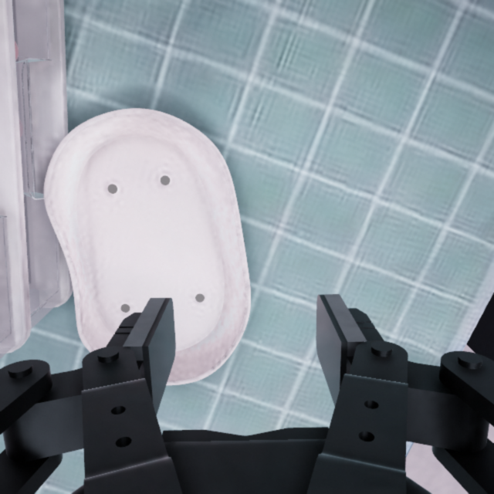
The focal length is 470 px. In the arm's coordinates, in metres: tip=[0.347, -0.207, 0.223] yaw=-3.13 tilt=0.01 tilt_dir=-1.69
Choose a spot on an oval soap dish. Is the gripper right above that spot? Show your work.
Oval soap dish: pixel (111, 197)
Where the gripper would land: (244, 232)
Error right in the picture ≈ -0.079 m
Error up in the picture ≈ 0.024 m
Picture right, in the arm's axes = (cos(yaw), sin(yaw)) = (cos(-3.13), sin(-3.13)) = (-1.000, -0.012)
Picture up, in the arm's axes = (-sin(yaw), cos(yaw)) = (0.012, -1.000)
Move = error right * picture right + error up * picture up = -0.079 * (-1.000, -0.012) + 0.024 * (0.012, -1.000) = (0.079, -0.023) m
New position = tip + move = (0.347, -0.207) + (0.079, -0.023) = (0.426, -0.230) m
Distance to move = sqrt(0.079^2 + (-0.023)^2) = 0.082 m
Lined up (within 0.02 m)? 0.082 >= 0.02, so no
